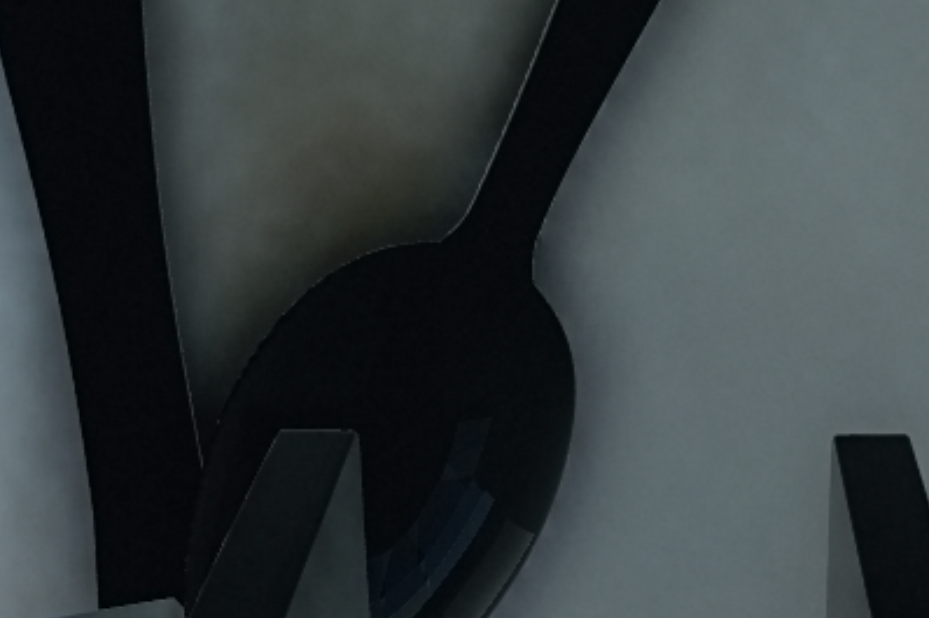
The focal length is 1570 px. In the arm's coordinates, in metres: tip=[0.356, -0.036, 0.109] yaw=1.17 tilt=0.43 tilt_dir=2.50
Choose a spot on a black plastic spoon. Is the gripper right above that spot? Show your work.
Black plastic spoon: pixel (449, 416)
Spot straight below the gripper: (571, 465)
Error right in the picture ≈ -0.014 m
Error up in the picture ≈ 0.007 m
Picture right, in the arm's axes = (cos(yaw), sin(yaw)) = (cos(1.17), sin(1.17)) = (0.390, 0.921)
Picture up, in the arm's axes = (-sin(yaw), cos(yaw)) = (-0.921, 0.390)
Move = error right × picture right + error up × picture up = -0.014 × (0.390, 0.921) + 0.007 × (-0.921, 0.390) = (-0.012, -0.010) m
Target = tip + move = (0.356, -0.036) + (-0.012, -0.010) = (0.344, -0.046) m
Length of the move = √((-0.012)² + (-0.010)²) = 0.016 m
Lined up (within 0.02 m)? 0.016 < 0.02, so yes
